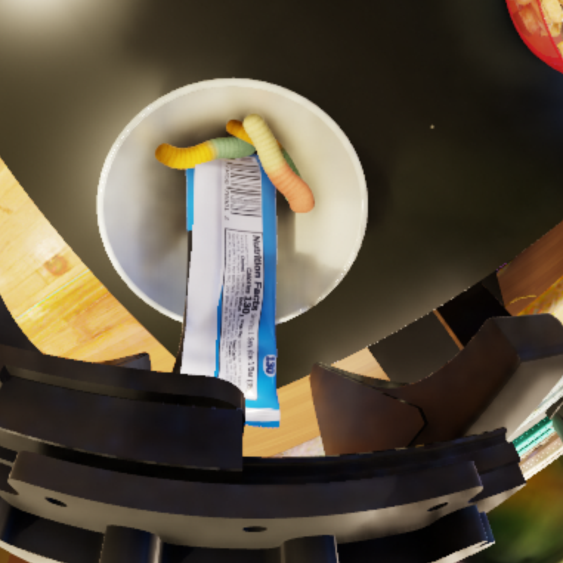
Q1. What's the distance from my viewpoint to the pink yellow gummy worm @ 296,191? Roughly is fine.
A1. Around 17 centimetres

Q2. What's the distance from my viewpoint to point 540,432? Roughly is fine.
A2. Around 28 centimetres

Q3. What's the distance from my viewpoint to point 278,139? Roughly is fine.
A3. Around 17 centimetres

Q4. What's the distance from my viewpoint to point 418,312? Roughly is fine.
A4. Around 27 centimetres

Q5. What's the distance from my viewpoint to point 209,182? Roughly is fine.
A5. Around 16 centimetres

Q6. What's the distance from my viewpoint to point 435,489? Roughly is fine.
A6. Around 3 centimetres

